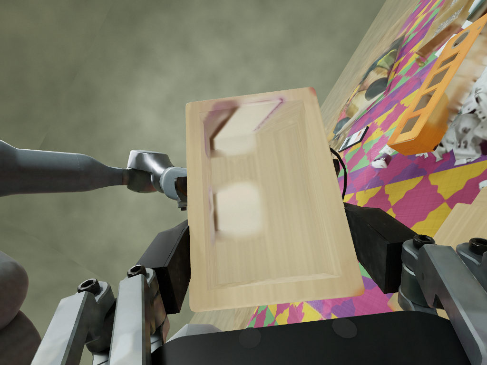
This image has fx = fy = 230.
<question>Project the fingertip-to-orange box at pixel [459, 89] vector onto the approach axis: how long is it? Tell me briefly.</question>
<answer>Approximately 27.0 cm.</answer>
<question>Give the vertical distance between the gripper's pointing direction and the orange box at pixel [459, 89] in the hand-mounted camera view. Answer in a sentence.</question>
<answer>Nudge it 9.6 cm up.</answer>
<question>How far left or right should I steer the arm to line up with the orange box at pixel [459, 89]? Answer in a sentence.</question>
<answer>It comes to 34.3 cm to the right.</answer>
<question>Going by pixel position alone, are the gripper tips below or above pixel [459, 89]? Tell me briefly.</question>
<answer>The gripper tips appear below pixel [459, 89] in the camera image.</answer>
